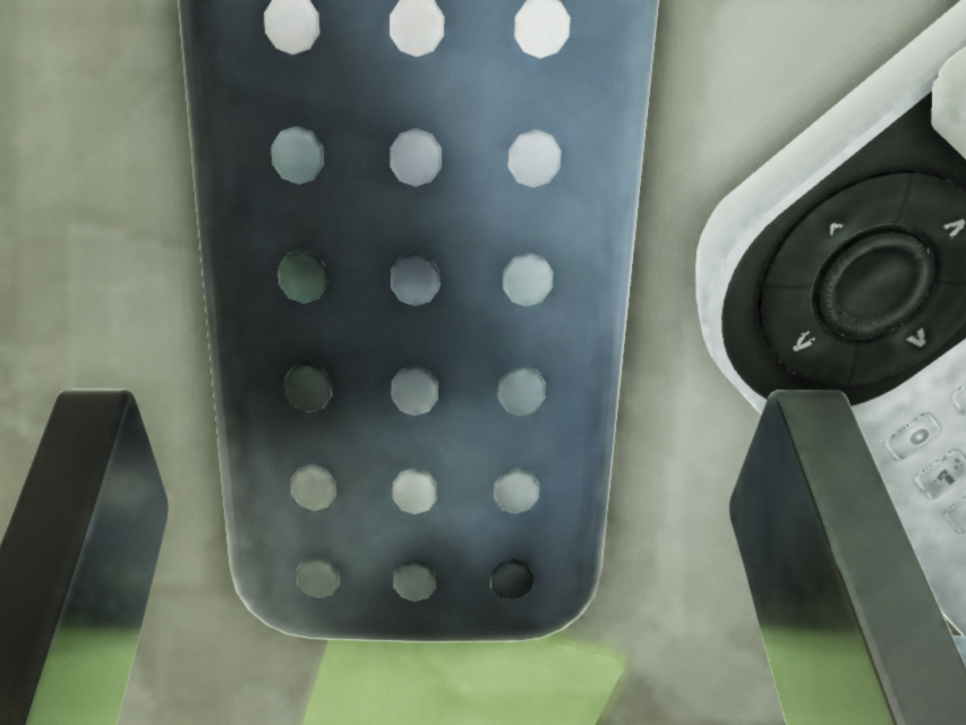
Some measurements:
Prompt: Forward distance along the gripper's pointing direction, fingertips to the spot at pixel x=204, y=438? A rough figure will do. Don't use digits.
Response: One inch.

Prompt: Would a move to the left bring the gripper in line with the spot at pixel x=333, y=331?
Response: Yes.

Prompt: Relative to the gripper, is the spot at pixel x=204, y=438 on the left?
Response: Yes.

